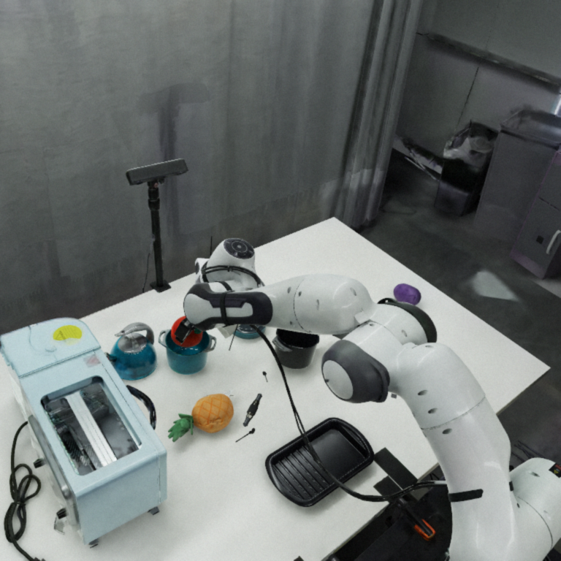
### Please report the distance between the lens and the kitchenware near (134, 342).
The distance from the camera to the kitchenware near (134, 342) is 148 centimeters.

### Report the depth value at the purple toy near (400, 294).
In camera coordinates, the purple toy near (400, 294) has a depth of 181 centimeters.

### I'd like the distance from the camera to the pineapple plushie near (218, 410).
The range from the camera to the pineapple plushie near (218, 410) is 137 centimeters.

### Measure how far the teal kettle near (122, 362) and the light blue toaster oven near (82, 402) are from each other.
In the real scene, the teal kettle near (122, 362) and the light blue toaster oven near (82, 402) are separated by 27 centimeters, point to point.

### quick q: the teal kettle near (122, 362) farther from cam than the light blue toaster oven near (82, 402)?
Yes.

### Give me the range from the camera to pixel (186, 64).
From the viewpoint of this photo, pixel (186, 64) is 204 centimeters away.

